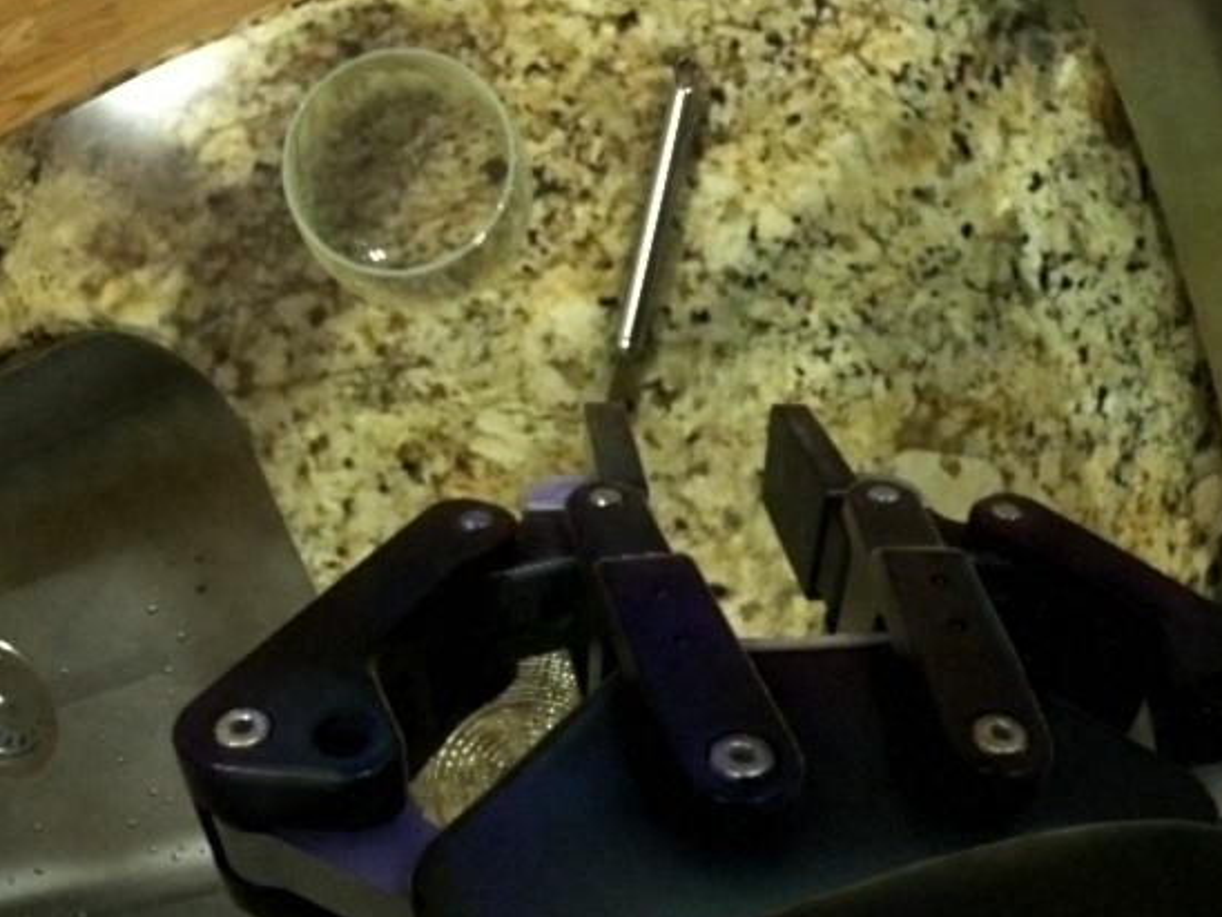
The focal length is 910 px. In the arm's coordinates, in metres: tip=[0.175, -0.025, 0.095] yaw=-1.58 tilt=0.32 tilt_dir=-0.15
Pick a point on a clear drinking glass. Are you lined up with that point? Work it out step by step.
Clear drinking glass: pixel (440, 188)
Going straight down, the gripper lands at: (594, 393)
Offset right in the picture ≈ -0.063 m
Offset up in the picture ≈ 0.081 m
Picture right, in the arm's axes = (cos(yaw), sin(yaw)) = (cos(-1.58), sin(-1.58)) = (-0.009, -1.000)
Picture up, in the arm's axes = (-sin(yaw), cos(yaw)) = (1.000, -0.009)
Move = offset right × picture right + offset up × picture up = -0.063 × (-0.009, -1.000) + 0.081 × (1.000, -0.009) = (0.082, 0.062) m
Target = tip + move = (0.175, -0.025) + (0.082, 0.062) = (0.257, 0.037) m
Distance to move = √(0.082² + 0.062²) = 0.103 m
Lined up (within 0.02 m)? 0.103 ≥ 0.02, so no
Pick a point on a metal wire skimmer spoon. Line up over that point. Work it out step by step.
Metal wire skimmer spoon: pixel (663, 172)
Going straight down, the gripper lands at: (594, 393)
Offset right in the picture ≈ 0.025 m
Offset up in the picture ≈ 0.087 m
Picture right, in the arm's axes = (cos(yaw), sin(yaw)) = (cos(-1.58), sin(-1.58)) = (-0.009, -1.000)
Picture up, in the arm's axes = (-sin(yaw), cos(yaw)) = (1.000, -0.009)
Move = offset right × picture right + offset up × picture up = 0.025 × (-0.009, -1.000) + 0.087 × (1.000, -0.009) = (0.087, -0.026) m
Target = tip + move = (0.175, -0.025) + (0.087, -0.026) = (0.262, -0.051) m
Distance to move = √(0.087² + (-0.026)²) = 0.091 m
Lined up to begin with (within 0.02 m)? 0.091 ≥ 0.02, so no
